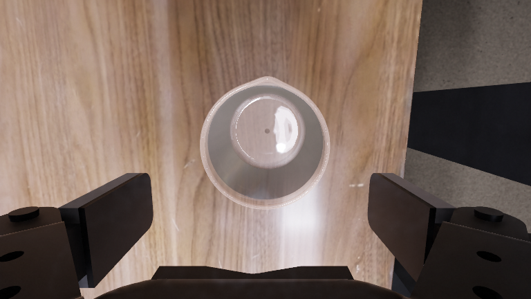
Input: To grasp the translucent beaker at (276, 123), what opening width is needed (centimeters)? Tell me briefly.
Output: The real-world width of the translucent beaker at (276, 123) is close to 7.2 centimeters.
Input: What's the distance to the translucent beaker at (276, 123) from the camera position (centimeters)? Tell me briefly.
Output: In this image, the depth of the translucent beaker at (276, 123) is roughly 23.7 centimeters.
